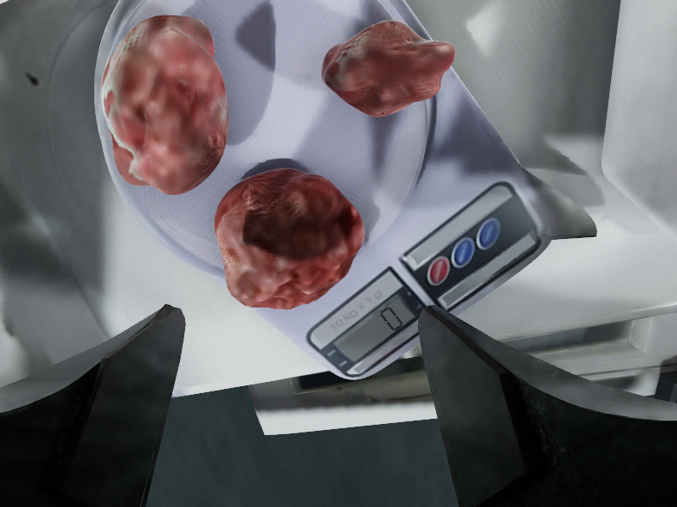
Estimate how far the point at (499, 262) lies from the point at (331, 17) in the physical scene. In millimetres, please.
153
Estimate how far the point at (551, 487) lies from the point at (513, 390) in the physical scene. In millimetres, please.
19
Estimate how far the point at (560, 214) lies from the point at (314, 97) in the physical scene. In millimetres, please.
146
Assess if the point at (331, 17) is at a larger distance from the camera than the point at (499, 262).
no
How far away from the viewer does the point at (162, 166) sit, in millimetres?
148
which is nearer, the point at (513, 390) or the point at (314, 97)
point at (513, 390)
